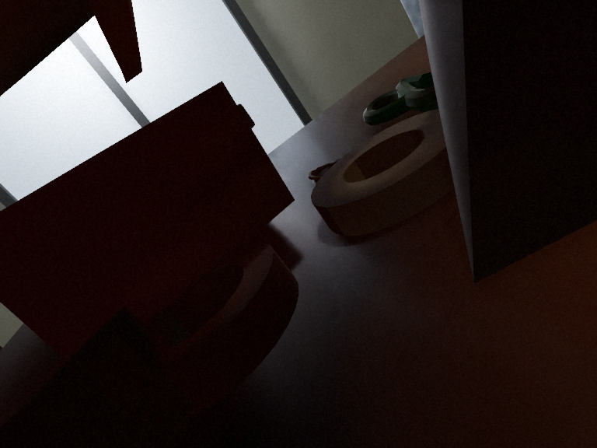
[request] distance from camera to the tape roll @ (x=357, y=197)? Round it. Don't use digits.
[reply] Four inches.
[request] Estimate how far from the lens the point at (x=420, y=117) is. Round it. Don't use digits.
[reply] Five inches.
[request] Tell me the distance between the camera and the point at (x=79, y=26). Round it. Don't use digits.
[reply] Eleven inches.
